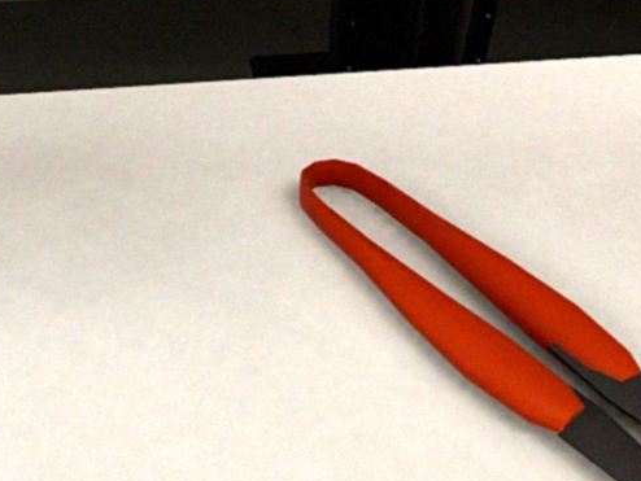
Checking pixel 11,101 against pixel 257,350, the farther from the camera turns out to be pixel 11,101.
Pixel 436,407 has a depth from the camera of 101 millimetres.
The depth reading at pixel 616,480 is 88 millimetres.
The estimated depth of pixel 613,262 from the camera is 133 millimetres.
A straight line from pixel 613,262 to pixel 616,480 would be 56 millimetres long.
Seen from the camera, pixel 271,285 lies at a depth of 122 millimetres.
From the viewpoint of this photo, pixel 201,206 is 143 millimetres away.
